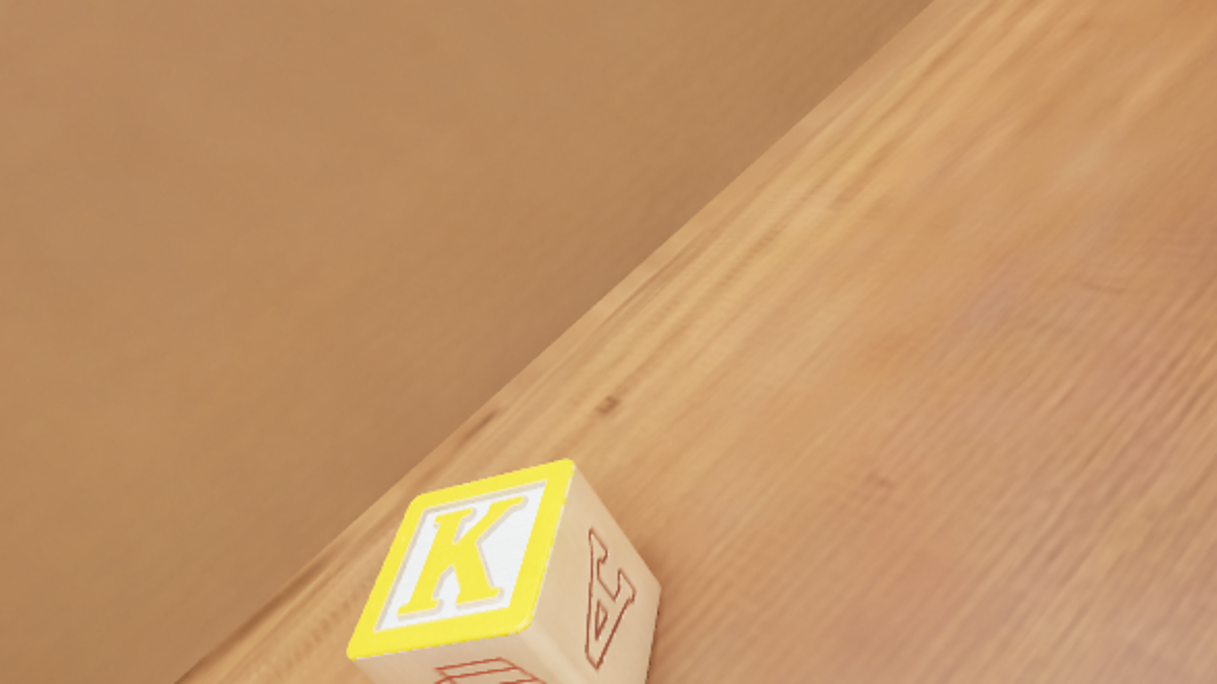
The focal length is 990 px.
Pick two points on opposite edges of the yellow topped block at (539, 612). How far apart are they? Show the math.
True size ≈ 4.6 cm
Edge pixels: (354, 632), (659, 600)
Size in pixels = sqrt((659 - 354)^2 + (632 - 600)^2) = 307 px
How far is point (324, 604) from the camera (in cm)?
19.9
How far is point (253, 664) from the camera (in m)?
0.194
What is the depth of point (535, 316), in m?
0.235
